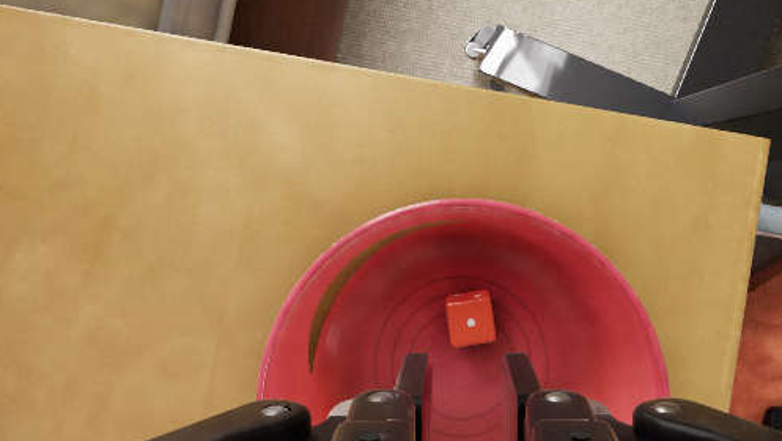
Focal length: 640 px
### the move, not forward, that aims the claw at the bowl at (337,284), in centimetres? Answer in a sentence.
Translate 4 cm left and 2 cm up.

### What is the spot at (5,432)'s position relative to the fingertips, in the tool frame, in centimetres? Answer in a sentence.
Shift 17 cm left, 4 cm down and 7 cm forward.

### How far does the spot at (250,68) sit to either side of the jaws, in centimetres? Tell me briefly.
8 cm left, more or less.

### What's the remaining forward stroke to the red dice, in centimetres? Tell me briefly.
Looks like 5 cm.

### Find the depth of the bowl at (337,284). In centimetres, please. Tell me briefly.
Roughly 22 cm from the viewpoint.

